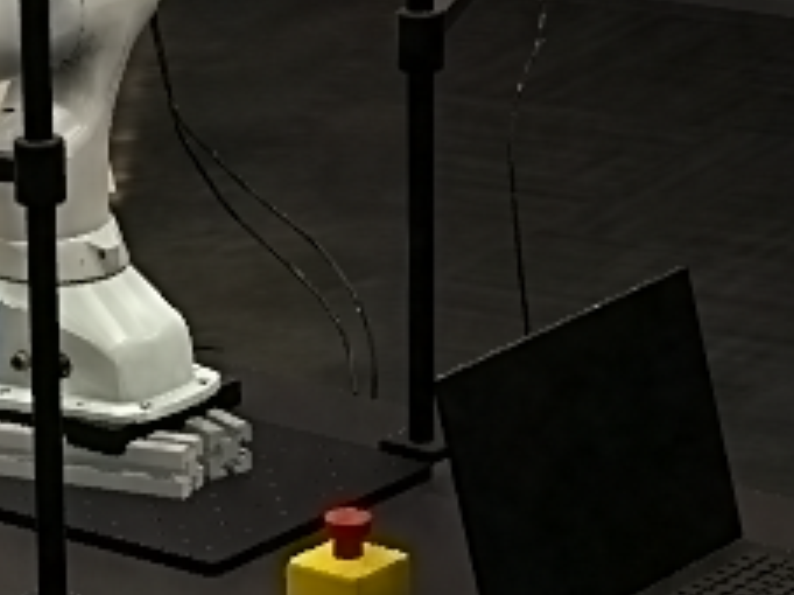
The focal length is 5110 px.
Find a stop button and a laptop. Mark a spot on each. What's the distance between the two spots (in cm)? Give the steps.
Stop button: pixel (351, 575), depth: about 403.3 cm
Laptop: pixel (620, 460), depth: about 406.5 cm
Gap across the image: about 23.6 cm
Depth gap = 406.5 - 403.3 = 3.2 cm
Total distance = sqrt(gap across the image^2 + depth gap^2) = sqrt(23.6^2 + 3.2^2) = 23.8 cm
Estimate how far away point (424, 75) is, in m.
4.251
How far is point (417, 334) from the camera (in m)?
4.340
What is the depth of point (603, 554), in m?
4.045
